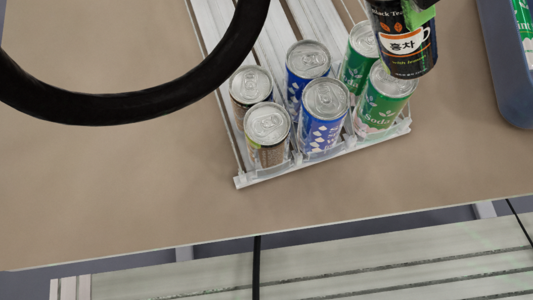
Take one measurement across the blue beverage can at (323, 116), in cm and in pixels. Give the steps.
Actual span ≈ 5.2 cm
Endpoints: (299, 113), (344, 119)
Span in pixels = sqrt((344 - 299)^2 + (119 - 113)^2) = 45 px
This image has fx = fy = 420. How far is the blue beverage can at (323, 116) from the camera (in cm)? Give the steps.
Distance = focal length * actual span / span in pixels = 420 * 5.2 / 45 = 48.5 cm
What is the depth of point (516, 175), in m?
0.552
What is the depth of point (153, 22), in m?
0.698
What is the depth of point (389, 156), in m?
0.575
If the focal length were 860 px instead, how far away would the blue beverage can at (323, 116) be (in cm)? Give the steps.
Distance = focal length * actual span / span in pixels = 860 * 5.2 / 45 = 99.4 cm
